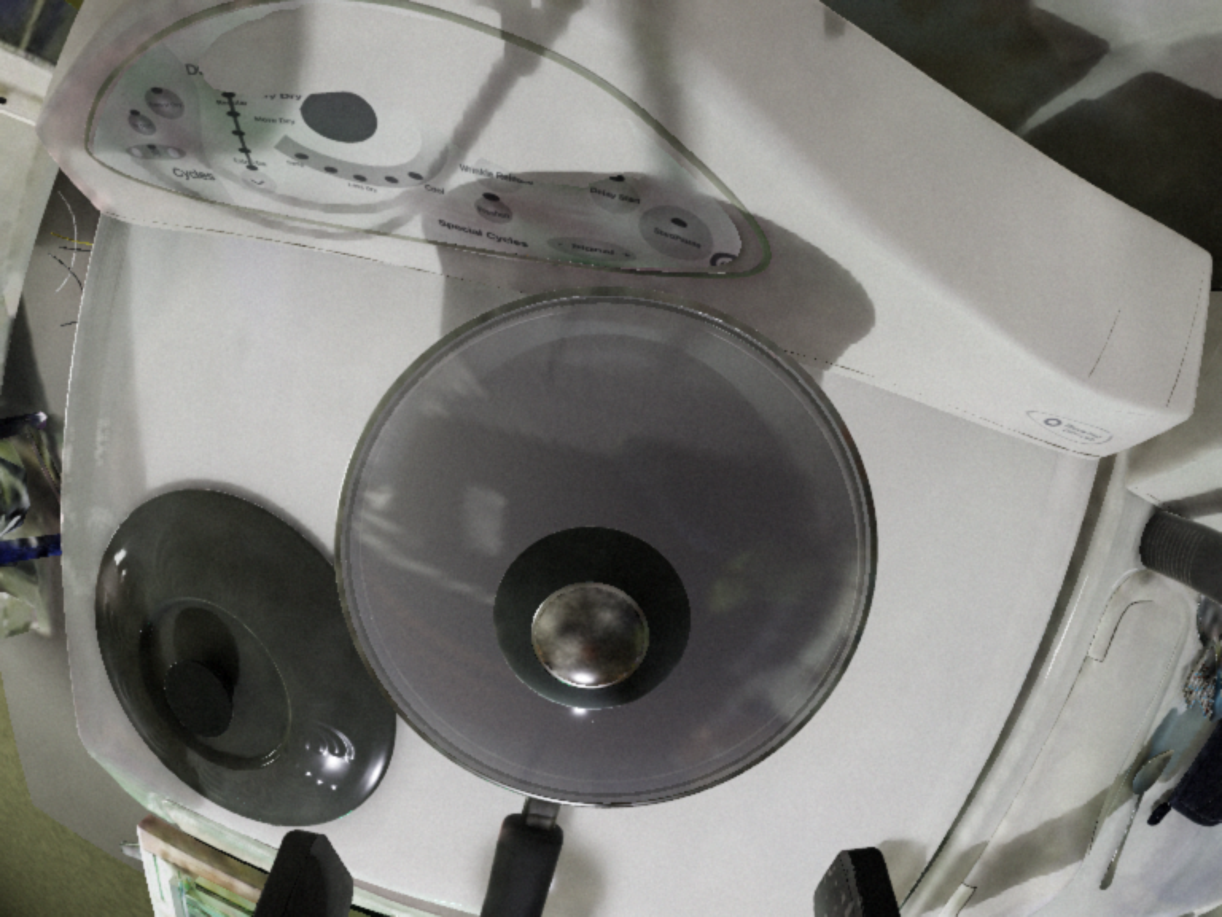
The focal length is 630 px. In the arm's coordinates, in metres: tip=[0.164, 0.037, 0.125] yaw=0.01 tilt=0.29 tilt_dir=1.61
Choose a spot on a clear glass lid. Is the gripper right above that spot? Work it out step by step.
Clear glass lid: pixel (575, 518)
Going straight down, the gripper lands at: (588, 686)
Error right in the image ≈ -0.005 m
Error up in the image ≈ 0.039 m
Image right, in the arm's axes = (cos(yaw), sin(yaw)) = (cos(0.01), sin(0.01)) = (1.000, 0.010)
Image up, in the arm's axes = (-sin(yaw), cos(yaw)) = (-0.010, 1.000)
Move = error right × image right + error up × image up = -0.005 × (1.000, 0.010) + 0.039 × (-0.010, 1.000) = (-0.005, 0.039) m
Target = tip + move = (0.164, 0.037) + (-0.005, 0.039) = (0.159, 0.076) m
Length of the move = √((-0.005)² + 0.039²) = 0.039 m
Lined up (within 0.02 m)? 0.039 ≥ 0.02, so no
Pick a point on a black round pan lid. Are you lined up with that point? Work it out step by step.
Black round pan lid: pixel (207, 577)
Going straight down, the gripper lands at: (588, 686)
Error right in the image ≈ -0.230 m
Error up in the image ≈ -0.030 m (measured parallel to the ground, though from here the point appears above the landing spot)
Image right, in the arm's axes = (cos(yaw), sin(yaw)) = (cos(0.01), sin(0.01)) = (1.000, 0.010)
Image up, in the arm's axes = (-sin(yaw), cos(yaw)) = (-0.010, 1.000)
Move = error right × image right + error up × image up = -0.230 × (1.000, 0.010) + (-0.030) × (-0.010, 1.000) = (-0.230, -0.032) m
Target = tip + move = (0.164, 0.037) + (-0.230, -0.032) = (-0.066, 0.005) m
Length of the move = √((-0.230)² + (-0.032)²) = 0.232 m
Lined up (within 0.02 m)? 0.232 ≥ 0.02, so no
